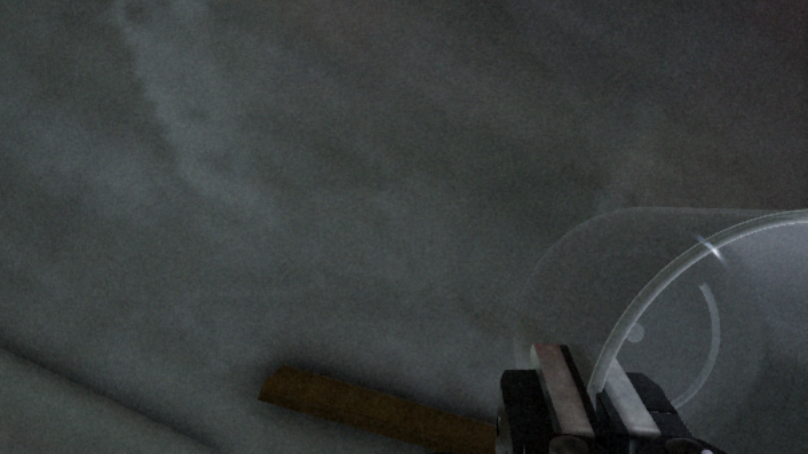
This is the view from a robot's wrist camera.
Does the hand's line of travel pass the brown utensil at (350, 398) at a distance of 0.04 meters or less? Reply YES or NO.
NO.
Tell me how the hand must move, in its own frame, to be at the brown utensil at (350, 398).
0.047 meters to the left, 0.046 meters down, 0.089 meters forward.
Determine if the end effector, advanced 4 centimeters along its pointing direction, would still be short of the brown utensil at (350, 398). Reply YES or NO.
YES.
